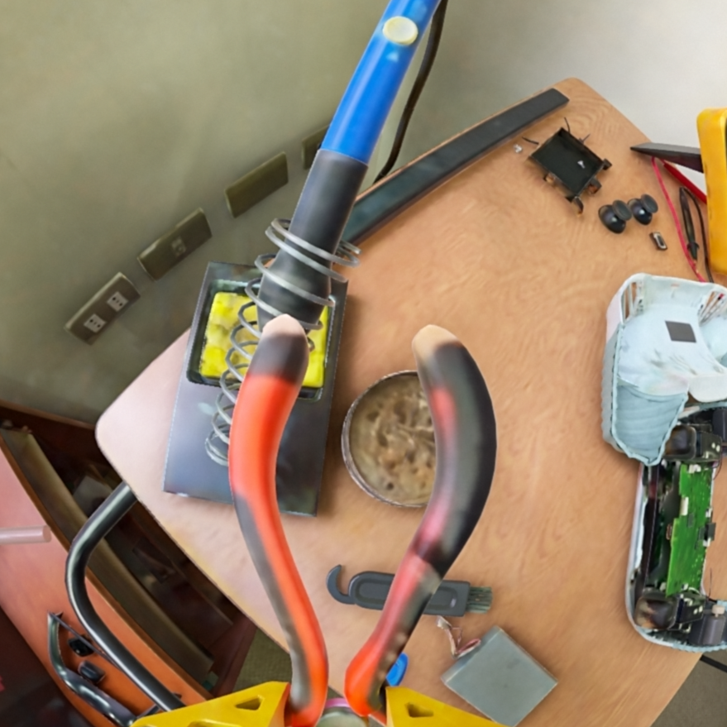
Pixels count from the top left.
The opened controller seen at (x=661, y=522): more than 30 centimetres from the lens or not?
No.
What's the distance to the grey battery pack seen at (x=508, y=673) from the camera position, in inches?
About 6.4 inches.
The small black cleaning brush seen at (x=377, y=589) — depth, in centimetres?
About 17.5 centimetres.
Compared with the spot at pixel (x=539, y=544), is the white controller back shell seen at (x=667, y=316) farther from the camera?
Yes.
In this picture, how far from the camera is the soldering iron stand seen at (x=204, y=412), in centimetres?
About 17.7 centimetres.
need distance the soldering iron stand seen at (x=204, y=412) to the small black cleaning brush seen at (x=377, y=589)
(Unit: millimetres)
About 116 millimetres.
